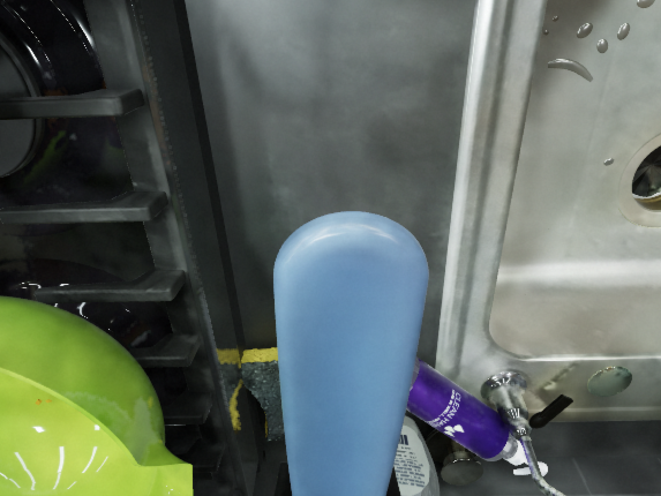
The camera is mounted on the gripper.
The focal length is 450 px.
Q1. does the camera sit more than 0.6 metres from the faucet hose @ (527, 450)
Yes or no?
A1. no

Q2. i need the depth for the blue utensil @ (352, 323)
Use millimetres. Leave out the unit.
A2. 52

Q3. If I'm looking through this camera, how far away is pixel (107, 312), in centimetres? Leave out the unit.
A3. 36.8

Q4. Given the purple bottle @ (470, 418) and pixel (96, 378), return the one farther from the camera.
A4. purple bottle @ (470, 418)

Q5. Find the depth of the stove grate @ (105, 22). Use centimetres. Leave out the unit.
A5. 22.9

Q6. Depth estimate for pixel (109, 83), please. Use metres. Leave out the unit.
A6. 0.244

